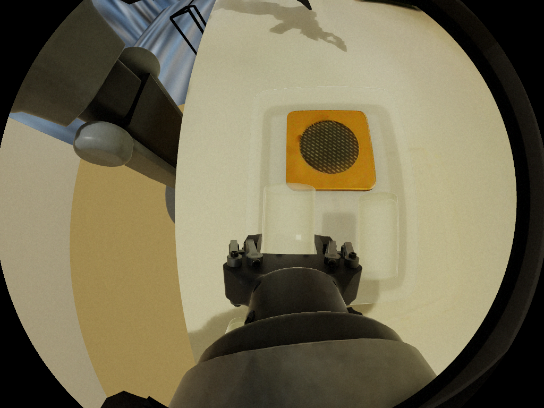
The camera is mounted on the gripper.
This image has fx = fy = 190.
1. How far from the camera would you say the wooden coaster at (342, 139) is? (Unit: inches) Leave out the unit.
11.5
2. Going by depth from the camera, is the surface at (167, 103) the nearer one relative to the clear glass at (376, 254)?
no
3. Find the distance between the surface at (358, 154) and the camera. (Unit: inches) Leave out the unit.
11.1
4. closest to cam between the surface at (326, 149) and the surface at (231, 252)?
surface at (231, 252)
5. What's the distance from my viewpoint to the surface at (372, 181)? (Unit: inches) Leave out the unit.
10.7
